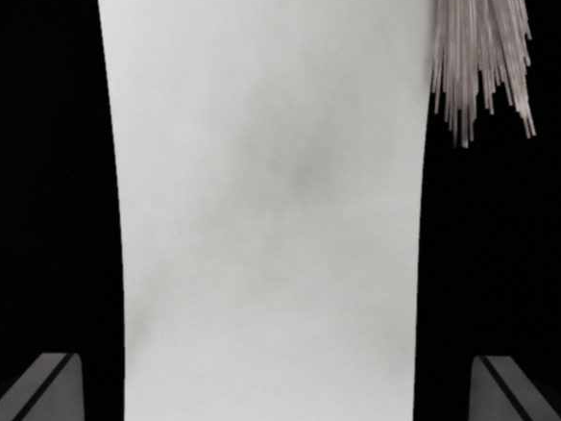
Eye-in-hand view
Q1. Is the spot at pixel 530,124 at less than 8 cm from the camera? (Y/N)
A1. N.

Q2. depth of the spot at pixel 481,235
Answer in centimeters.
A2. 15.3 cm.

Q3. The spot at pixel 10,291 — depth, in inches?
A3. 6.1 in.

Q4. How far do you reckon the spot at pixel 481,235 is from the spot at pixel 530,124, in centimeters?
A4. 2.6 cm.

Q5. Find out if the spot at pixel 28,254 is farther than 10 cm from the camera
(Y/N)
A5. Y.

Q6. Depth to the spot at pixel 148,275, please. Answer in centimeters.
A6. 15.3 cm.

